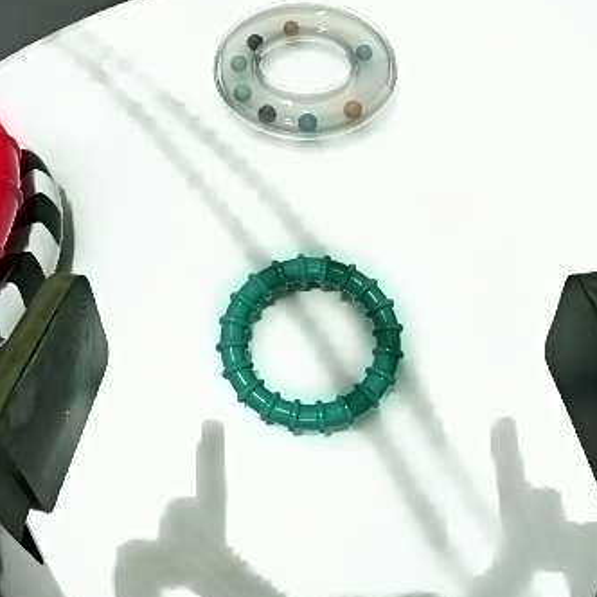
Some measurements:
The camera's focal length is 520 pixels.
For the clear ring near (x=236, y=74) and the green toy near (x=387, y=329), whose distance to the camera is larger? the clear ring
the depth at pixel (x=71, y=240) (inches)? Depth: 7.7 in.
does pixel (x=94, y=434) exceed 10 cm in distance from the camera Yes
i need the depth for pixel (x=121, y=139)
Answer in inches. Around 8.4 in.
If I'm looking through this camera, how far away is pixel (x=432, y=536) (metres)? It's roughly 0.159 m from the lens.
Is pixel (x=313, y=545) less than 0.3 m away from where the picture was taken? Yes
